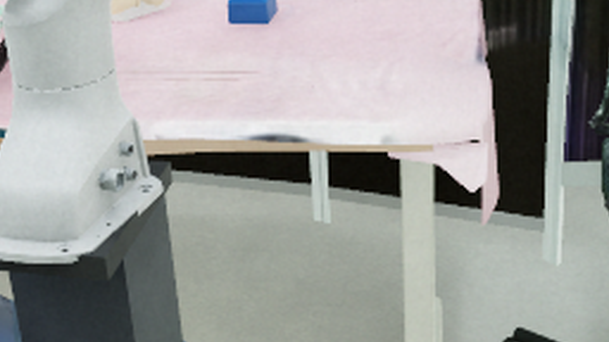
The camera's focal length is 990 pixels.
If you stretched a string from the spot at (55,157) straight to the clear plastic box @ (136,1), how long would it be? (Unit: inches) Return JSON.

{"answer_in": 28.9}

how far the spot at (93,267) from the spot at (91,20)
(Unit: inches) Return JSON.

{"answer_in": 9.6}

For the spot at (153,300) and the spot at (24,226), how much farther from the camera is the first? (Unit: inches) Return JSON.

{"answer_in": 6.8}

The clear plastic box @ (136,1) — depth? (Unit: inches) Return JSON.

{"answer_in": 64.5}

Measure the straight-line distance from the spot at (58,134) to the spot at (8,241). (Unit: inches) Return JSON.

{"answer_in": 4.6}

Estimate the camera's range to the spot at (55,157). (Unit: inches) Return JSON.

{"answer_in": 37.7}

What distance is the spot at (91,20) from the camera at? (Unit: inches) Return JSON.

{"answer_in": 37.7}

